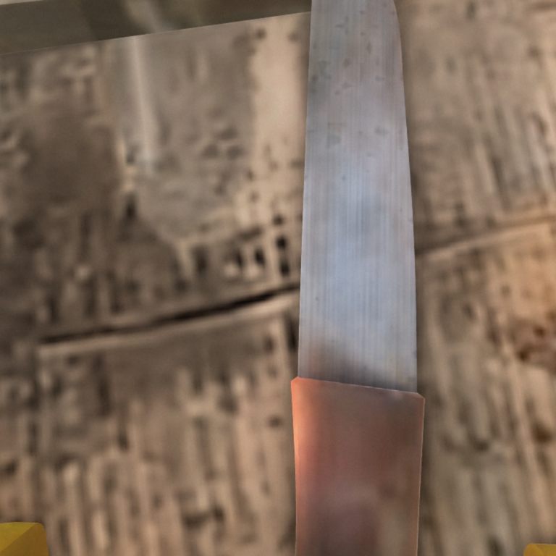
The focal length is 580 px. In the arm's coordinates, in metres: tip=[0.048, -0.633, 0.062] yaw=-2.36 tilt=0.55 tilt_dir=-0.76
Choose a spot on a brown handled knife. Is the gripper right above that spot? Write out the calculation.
Brown handled knife: at (356, 122)
Going straight down, the gripper lands at: (279, 545)
Offset right in the image: about 0.011 m
Offset up in the image: about 0.072 m
Image right, in the arm's axes = (cos(yaw), sin(yaw)) = (cos(-2.36), sin(-2.36)) = (-0.710, -0.704)
Image up, in the arm's axes = (-sin(yaw), cos(yaw)) = (0.704, -0.710)
Move = offset right * image right + offset up * image up = 0.011 * (-0.710, -0.704) + 0.072 * (0.704, -0.710) = (0.043, -0.059) m
New position = tip + move = (0.048, -0.633) + (0.043, -0.059) = (0.091, -0.692) m
Length of the move = sqrt(0.043^2 + (-0.059)^2) = 0.073 m
Lined up (within 0.02 m)? 0.073 >= 0.02, so no
